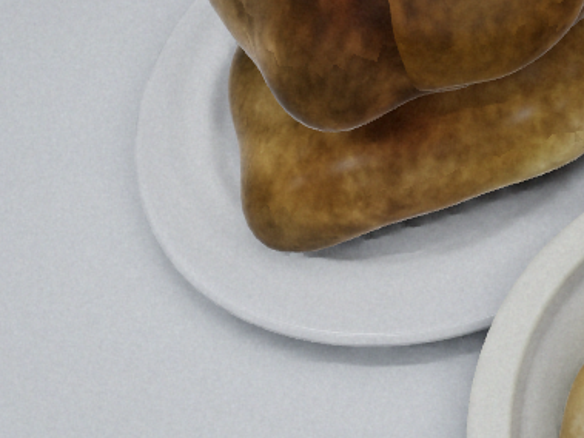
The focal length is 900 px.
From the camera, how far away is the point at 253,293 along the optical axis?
0.27 metres

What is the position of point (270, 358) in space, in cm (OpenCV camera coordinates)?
(-0.6, 4.1, 26.8)

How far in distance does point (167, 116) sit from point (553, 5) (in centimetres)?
15.2

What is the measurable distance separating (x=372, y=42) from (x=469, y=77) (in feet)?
0.08

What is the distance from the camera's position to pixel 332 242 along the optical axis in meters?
0.27

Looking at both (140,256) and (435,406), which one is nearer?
(435,406)

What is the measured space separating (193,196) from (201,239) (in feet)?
0.06

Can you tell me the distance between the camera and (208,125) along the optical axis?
1.028ft

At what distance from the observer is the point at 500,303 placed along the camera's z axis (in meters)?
0.24

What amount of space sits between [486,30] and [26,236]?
0.19 m

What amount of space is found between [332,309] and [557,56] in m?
0.09

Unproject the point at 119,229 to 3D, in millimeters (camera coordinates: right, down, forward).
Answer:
(-60, 3, 314)

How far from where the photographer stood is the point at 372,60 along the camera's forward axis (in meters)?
0.22

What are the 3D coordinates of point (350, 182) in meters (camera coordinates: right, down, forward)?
(0.016, -0.010, 0.252)

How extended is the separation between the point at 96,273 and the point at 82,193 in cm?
3.6

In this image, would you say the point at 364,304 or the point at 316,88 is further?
the point at 364,304

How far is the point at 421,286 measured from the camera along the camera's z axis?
0.25 metres

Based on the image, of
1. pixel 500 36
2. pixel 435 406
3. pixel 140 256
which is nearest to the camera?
pixel 500 36

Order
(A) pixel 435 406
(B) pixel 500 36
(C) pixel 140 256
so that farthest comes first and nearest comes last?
1. (C) pixel 140 256
2. (A) pixel 435 406
3. (B) pixel 500 36

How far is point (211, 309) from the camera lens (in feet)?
0.93

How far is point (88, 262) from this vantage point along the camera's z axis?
0.31 meters

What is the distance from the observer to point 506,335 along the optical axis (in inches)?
8.90
